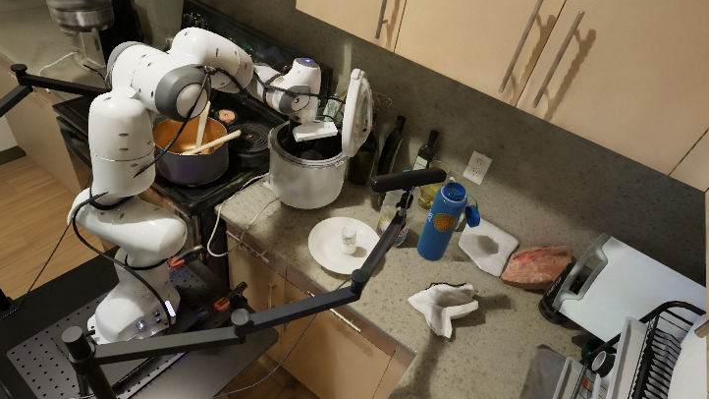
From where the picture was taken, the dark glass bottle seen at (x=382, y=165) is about 157 cm away.
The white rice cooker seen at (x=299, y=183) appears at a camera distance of 132 cm.
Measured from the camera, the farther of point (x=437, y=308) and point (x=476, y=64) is point (x=437, y=308).
